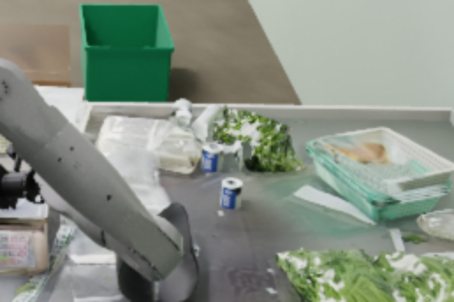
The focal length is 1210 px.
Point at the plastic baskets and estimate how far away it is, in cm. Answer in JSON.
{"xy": [395, 164], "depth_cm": 337.1}
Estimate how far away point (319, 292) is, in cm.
274.7
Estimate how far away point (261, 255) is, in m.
2.999
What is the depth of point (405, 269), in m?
2.843
